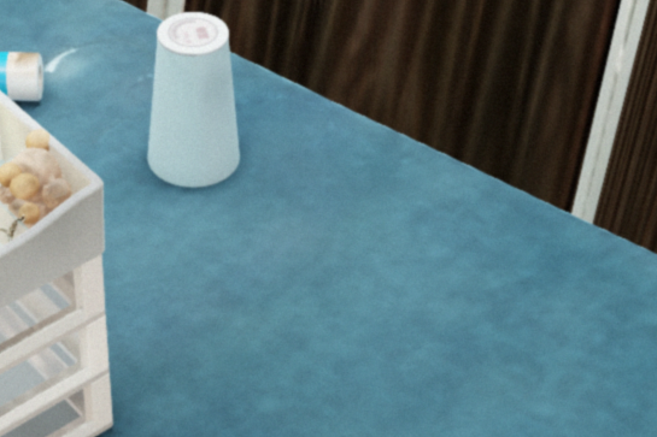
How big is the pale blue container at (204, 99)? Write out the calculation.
Physical size: about 15.4 cm
Edges: (191, 187), (204, 13)
Size in pixels = sqrt((204 - 191)^2 + (187 - 13)^2) = 174 px
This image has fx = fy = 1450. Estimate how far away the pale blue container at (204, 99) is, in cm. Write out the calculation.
Distance from the camera = focal length * physical size / size in pixels = 1450 * 15.4 / 174 = 128.3 cm
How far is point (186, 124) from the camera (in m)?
1.250
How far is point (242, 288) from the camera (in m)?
1.205
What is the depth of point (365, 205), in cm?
127.7
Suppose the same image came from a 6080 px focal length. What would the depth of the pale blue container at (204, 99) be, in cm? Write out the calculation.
Distance from the camera = focal length * physical size / size in pixels = 6080 * 15.4 / 174 = 538.1 cm
